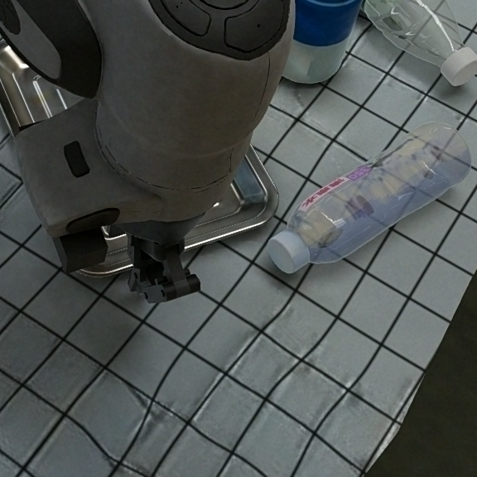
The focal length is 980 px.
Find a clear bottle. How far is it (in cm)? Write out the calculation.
Position in the image: (431, 169)
Edges: (363, 164), (399, 220)
Size in pixels = √((399 - 363)² + (220 - 164)²) = 67 px
Actual size ≈ 5.2 cm
Depth = focal length × actual size / size in pixels = 980 × 5.2 / 67 = 76.1 cm
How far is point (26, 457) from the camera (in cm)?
69.4
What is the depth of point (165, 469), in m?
0.692
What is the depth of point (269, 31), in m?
0.437
